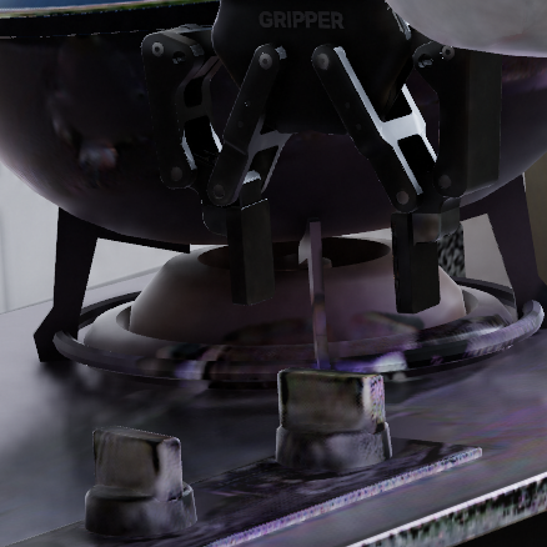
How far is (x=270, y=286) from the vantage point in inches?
62.59

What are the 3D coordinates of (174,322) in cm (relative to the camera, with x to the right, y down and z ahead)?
(-4.2, 2.1, 177.5)

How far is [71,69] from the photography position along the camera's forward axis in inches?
66.31

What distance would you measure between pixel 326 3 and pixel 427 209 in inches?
3.30

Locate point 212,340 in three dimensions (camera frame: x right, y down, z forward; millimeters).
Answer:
(-25, 28, 1761)

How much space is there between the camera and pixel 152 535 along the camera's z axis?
4.832ft

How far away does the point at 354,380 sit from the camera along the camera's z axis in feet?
5.137

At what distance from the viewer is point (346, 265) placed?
185.3cm

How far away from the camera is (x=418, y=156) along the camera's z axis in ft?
5.076

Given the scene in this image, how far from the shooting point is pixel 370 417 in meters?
1.565

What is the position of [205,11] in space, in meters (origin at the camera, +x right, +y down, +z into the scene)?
(-0.032, -0.122, 1.951)

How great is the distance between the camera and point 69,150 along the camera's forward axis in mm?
1715

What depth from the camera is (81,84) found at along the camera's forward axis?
1.685 metres
